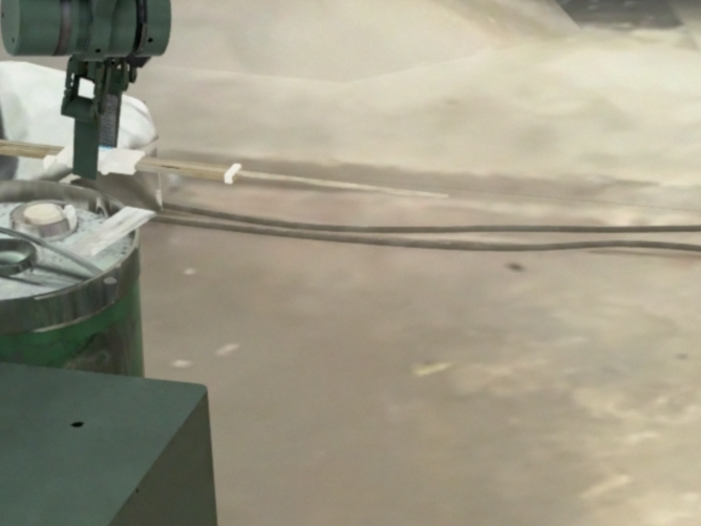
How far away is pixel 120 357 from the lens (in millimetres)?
4086

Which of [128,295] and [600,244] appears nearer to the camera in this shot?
[128,295]

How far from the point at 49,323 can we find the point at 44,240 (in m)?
0.103

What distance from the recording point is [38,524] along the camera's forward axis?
3700 millimetres

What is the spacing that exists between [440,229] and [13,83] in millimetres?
537

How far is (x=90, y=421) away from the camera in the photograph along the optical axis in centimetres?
386.8

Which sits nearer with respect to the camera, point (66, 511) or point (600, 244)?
point (66, 511)

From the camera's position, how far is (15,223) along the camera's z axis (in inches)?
163.25

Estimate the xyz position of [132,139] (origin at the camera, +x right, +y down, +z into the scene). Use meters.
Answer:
(-0.258, -0.147, 4.960)

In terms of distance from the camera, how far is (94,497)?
3739mm

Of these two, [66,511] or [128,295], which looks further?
[128,295]

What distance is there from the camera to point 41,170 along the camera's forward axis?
492.5 centimetres

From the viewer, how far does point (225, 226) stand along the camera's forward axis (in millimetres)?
4959

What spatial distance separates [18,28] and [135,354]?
0.682m

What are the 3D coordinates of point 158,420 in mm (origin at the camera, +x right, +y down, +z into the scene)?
(-177, 145, 3863)

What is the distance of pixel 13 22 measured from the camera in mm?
3519

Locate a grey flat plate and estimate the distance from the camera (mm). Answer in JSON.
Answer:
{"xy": [101, 242], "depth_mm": 4101}

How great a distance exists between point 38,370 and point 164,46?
0.521 metres
